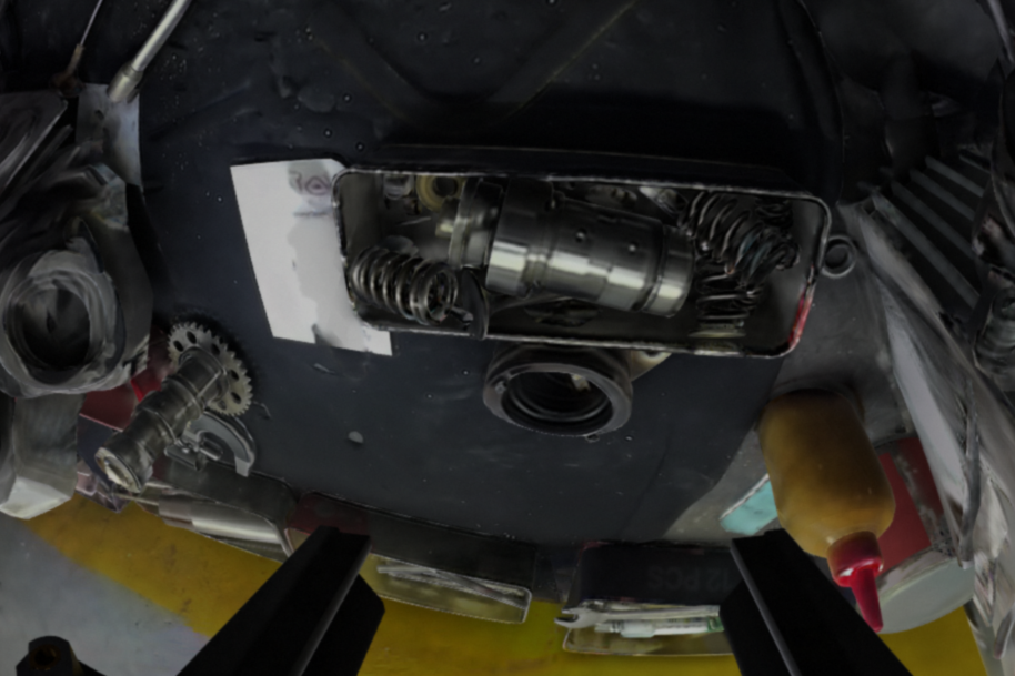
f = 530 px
Width-wise, the valve spring near [416, 264] comes in at 21 mm.
The stepped steel shaft near [533, 232] is at a depth of 165 mm.
The depth of the valve spring near [416, 264] is 175 mm.
The valve spring near [416, 264] and the stepped steel shaft near [533, 232] are 43 mm apart.
